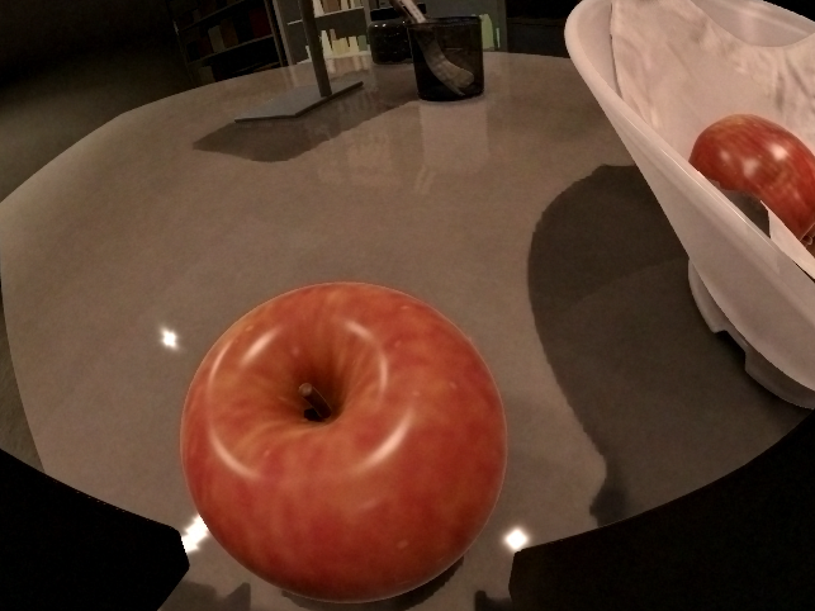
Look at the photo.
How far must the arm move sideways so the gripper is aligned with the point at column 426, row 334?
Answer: right by 1.9 centimeters
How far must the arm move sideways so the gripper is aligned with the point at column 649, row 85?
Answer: right by 15.3 centimeters
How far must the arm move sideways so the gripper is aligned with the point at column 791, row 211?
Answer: right by 16.9 centimeters
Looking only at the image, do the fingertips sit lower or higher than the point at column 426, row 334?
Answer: lower
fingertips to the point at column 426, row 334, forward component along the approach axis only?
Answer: 1.4 centimeters
